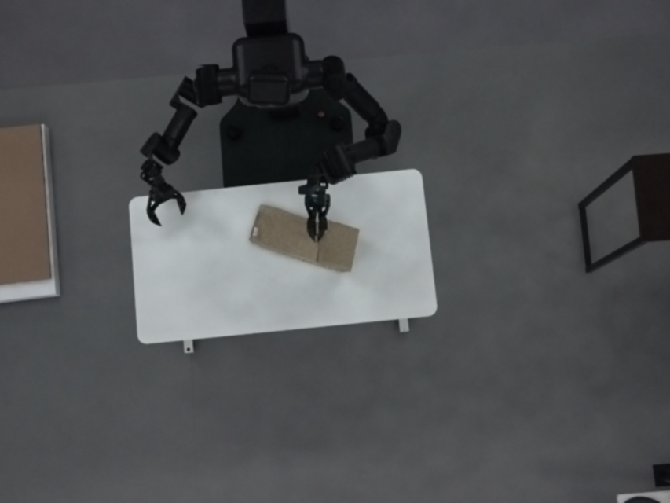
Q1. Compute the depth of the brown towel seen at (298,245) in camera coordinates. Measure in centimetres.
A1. 390 cm

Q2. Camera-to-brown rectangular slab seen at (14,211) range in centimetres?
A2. 465 cm

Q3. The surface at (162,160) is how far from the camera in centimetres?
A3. 374 cm

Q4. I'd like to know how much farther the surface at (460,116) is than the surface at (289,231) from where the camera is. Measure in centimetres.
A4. 89 cm

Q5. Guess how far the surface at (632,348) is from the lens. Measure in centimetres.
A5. 463 cm

